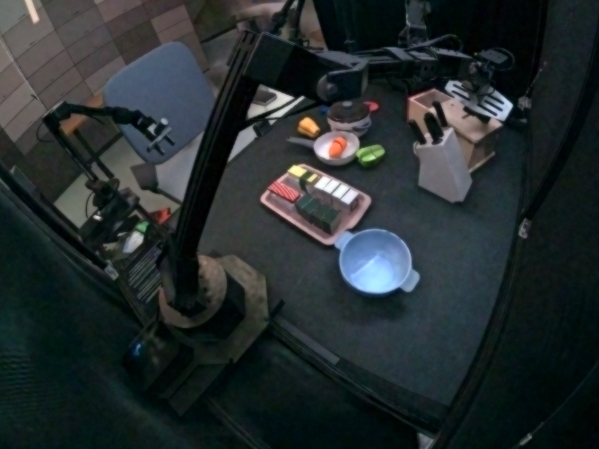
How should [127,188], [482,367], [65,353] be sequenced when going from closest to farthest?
[65,353]
[482,367]
[127,188]

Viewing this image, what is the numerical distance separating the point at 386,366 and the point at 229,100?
41.5cm

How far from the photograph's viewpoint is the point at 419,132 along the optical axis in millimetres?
465

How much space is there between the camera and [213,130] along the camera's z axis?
0.23m

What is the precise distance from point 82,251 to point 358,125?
0.74 m

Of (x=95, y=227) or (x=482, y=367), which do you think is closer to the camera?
(x=482, y=367)

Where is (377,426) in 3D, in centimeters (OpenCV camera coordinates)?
(12.2, 30.3, 31.5)

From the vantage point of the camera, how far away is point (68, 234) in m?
0.43

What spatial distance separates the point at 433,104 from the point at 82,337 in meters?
0.75

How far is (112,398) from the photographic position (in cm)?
24.7

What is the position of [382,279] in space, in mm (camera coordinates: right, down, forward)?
(147, 97, 455)

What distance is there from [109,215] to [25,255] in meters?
0.41

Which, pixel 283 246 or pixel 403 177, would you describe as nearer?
pixel 283 246

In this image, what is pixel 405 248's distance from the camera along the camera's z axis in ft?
1.40

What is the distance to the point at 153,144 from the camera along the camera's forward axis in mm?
684

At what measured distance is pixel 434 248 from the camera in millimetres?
469

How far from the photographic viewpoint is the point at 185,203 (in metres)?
0.29
